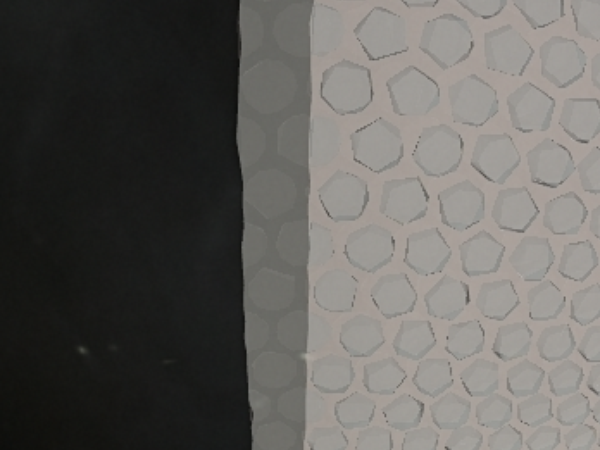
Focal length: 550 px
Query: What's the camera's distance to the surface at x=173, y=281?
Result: That's 11.5 cm.
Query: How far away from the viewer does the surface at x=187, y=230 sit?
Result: Approximately 11.1 cm.
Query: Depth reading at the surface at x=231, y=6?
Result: Depth: 9.5 cm.
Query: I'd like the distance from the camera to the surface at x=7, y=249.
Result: Around 11.1 cm.
